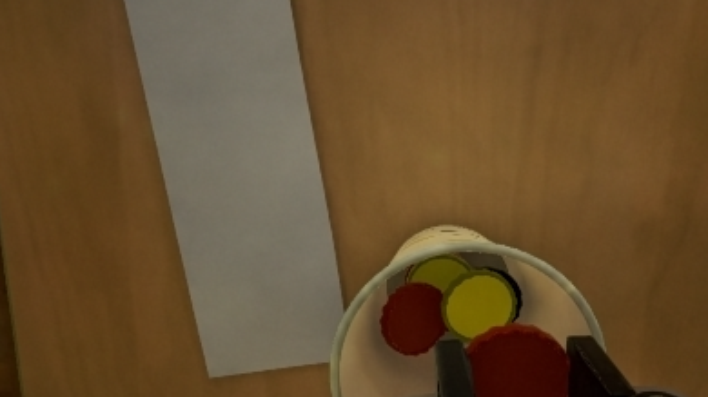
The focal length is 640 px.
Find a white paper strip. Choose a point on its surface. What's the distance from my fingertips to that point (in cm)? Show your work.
Where the fingertips would meet: pixel (512, 370), depth ≈ 17.1 cm
White paper strip: pixel (265, 154), depth ≈ 29.2 cm
Forward = object depth − fingertip depth = 29.2 − 17.1 = 12.1 cm
Right of the fingertips ≈ -9.4 cm
Down from the fingertips ≈ -8.2 cm
Total distance = √(forward² + right² + down²) = √(12.1² + (-9.4)² + (-8.2)²) = 17.4 cm
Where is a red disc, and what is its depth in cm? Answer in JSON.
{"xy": [416, 330], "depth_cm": 26.8}
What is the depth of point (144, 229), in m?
0.30
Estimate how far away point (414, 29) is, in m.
0.28
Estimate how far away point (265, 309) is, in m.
0.31
